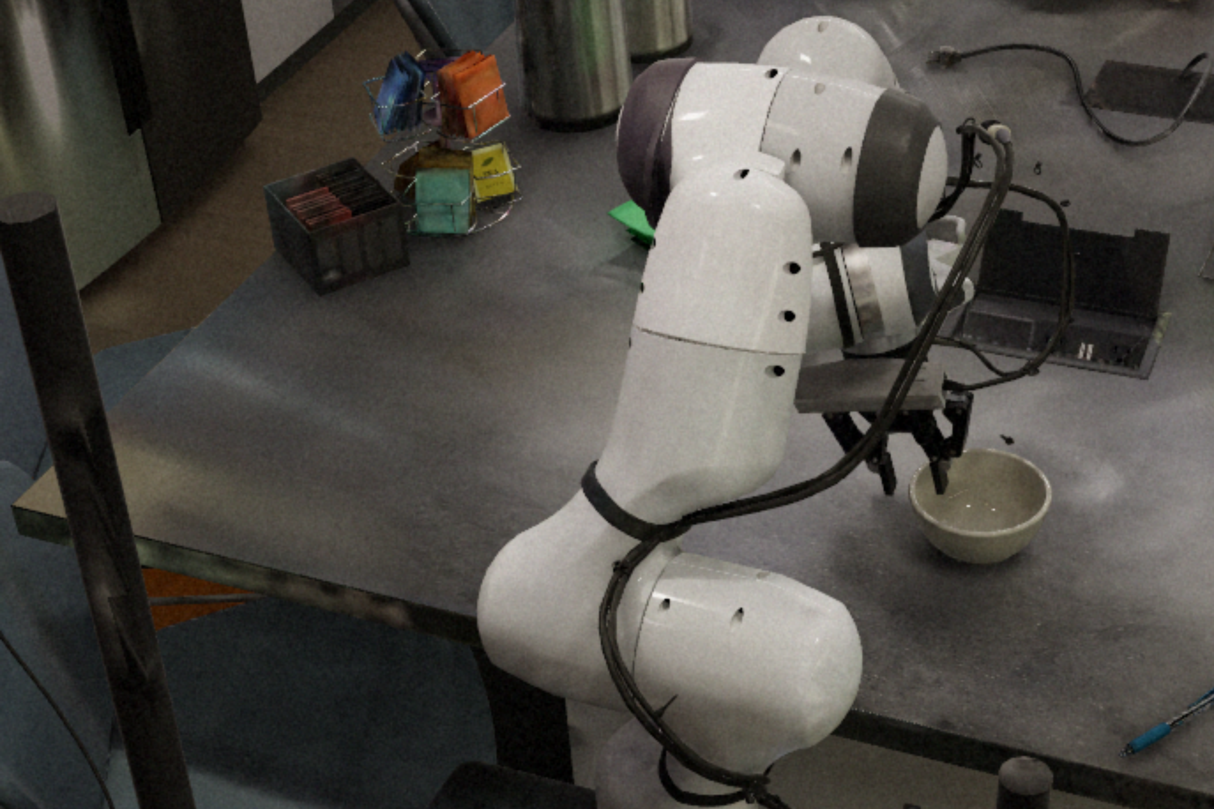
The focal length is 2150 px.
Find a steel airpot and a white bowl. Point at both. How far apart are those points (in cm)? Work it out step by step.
Steel airpot: pixel (582, 71), depth ≈ 267.6 cm
White bowl: pixel (985, 523), depth ≈ 204.9 cm
Difference in the image plane ≈ 67.1 cm
Depth difference = 267.6 - 204.9 = 62.7 cm
Total distance = √(difference in the image plane² + depth difference²) = √(67.1² + 62.7²) = 91.8 cm
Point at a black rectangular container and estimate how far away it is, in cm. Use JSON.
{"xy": [320, 255], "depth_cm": 241.3}
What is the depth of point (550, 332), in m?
2.360
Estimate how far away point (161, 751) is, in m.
1.280
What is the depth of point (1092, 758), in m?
1.802
